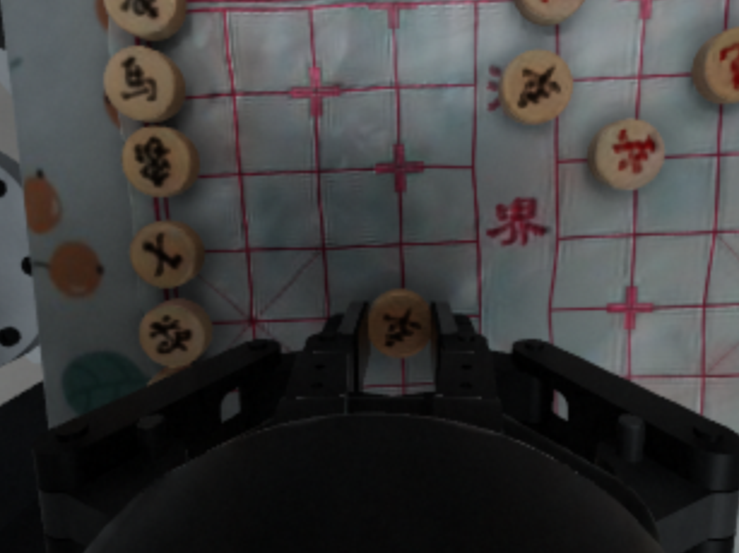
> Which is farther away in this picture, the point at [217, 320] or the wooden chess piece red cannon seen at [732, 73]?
the point at [217, 320]
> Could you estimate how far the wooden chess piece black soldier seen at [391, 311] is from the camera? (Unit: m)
~0.175 m
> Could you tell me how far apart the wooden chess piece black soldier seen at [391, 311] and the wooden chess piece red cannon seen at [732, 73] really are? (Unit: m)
~0.143 m
